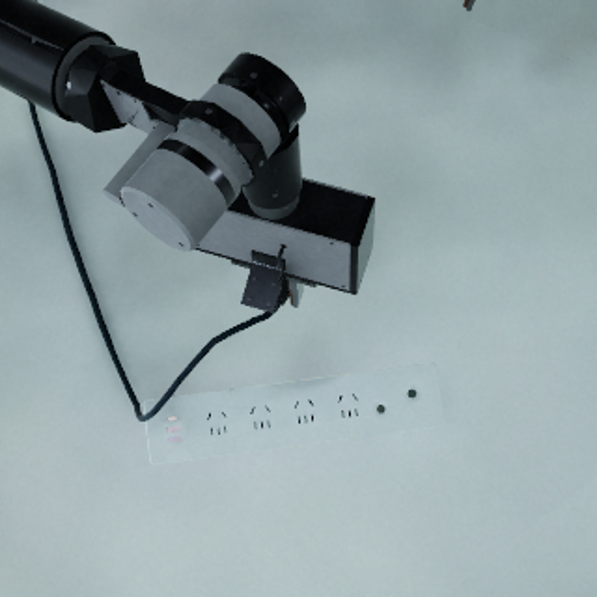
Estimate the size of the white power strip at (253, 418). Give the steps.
True size ≈ 27.7 cm
Edges: (147, 433), (439, 394)
Size in the image = √((439 − 147)² + (433 − 394)²) = 295 px
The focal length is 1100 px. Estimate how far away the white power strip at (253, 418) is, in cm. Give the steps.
Depth = focal length × true size ÷ size in the image = 1100 × 27.7 ÷ 295 = 103.3 cm
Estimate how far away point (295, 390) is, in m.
1.033
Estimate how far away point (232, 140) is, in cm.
63.9
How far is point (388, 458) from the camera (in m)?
1.029
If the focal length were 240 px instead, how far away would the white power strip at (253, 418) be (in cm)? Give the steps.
Depth = focal length × true size ÷ size in the image = 240 × 27.7 ÷ 295 = 22.5 cm
